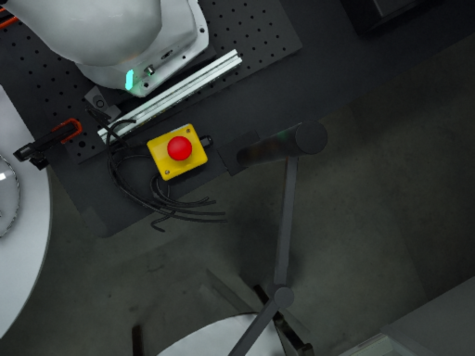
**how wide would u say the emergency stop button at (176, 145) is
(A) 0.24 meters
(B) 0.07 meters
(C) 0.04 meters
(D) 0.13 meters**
(C)

